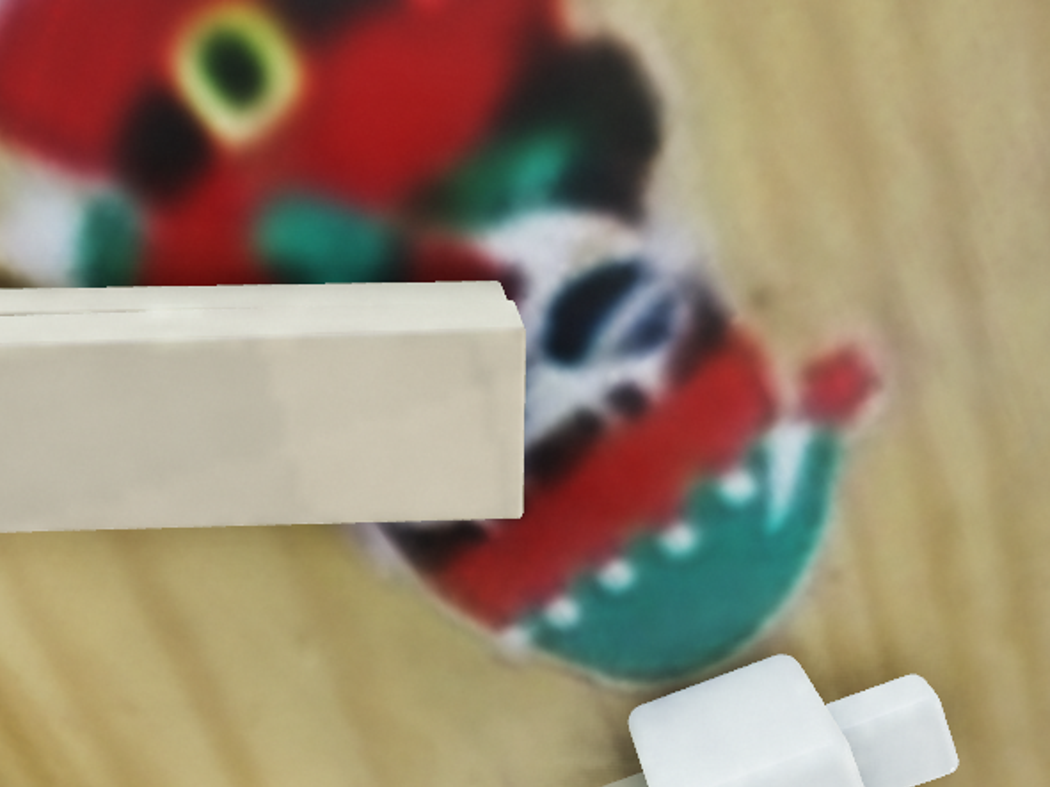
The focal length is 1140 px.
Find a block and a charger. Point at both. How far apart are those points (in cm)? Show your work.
Block: pixel (66, 382), depth ≈ 13.3 cm
Charger: pixel (759, 734), depth ≈ 16.3 cm
Difference in the image plane ≈ 10.2 cm
Depth difference = 16.3 - 13.3 = 3.0 cm
Total distance = √(difference in the image plane² + depth difference²) = √(10.2² + 3.0²) = 10.6 cm
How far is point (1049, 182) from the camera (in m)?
0.151
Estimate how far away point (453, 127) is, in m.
0.149
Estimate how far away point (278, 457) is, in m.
0.137
